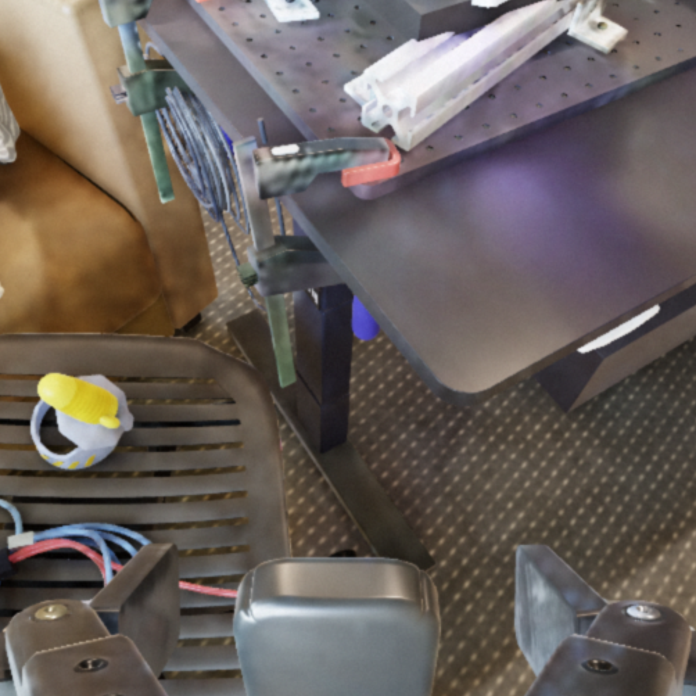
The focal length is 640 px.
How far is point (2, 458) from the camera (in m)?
0.629
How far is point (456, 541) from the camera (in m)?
1.023
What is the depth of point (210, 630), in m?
0.553
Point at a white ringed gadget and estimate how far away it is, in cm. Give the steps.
Pixel: (101, 416)
Endpoints: (31, 419), (132, 423)
Size in the image = sqrt((132 - 31)**2 + (423 - 419)**2) = 101 px
True size ~ 9.9 cm
Depth = focal length * true size / size in the image = 640 * 9.9 / 101 = 62.7 cm
